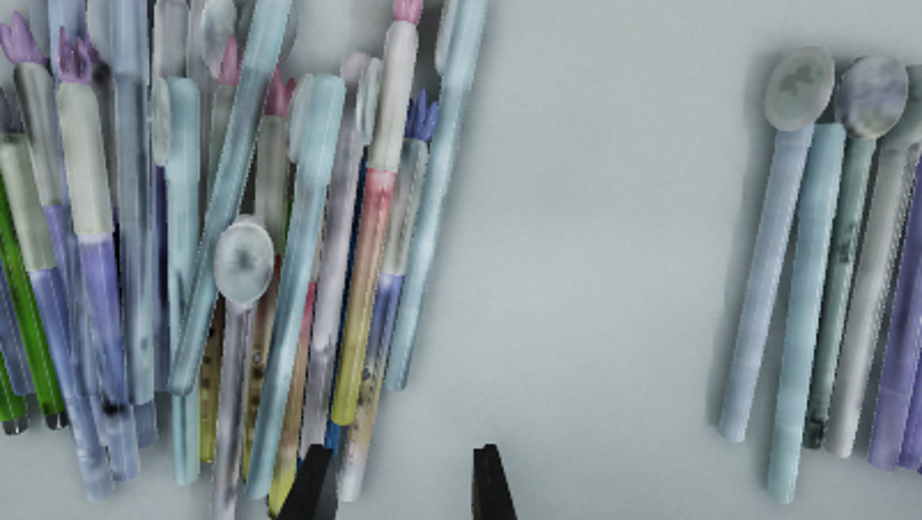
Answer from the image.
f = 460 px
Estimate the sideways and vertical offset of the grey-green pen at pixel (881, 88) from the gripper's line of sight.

Needs 0.164 metres right and 0.114 metres up to point at the grey-green pen at pixel (881, 88).

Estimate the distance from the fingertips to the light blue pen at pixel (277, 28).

Close to 0.153 metres.

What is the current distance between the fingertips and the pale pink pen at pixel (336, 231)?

My estimate: 0.082 metres.

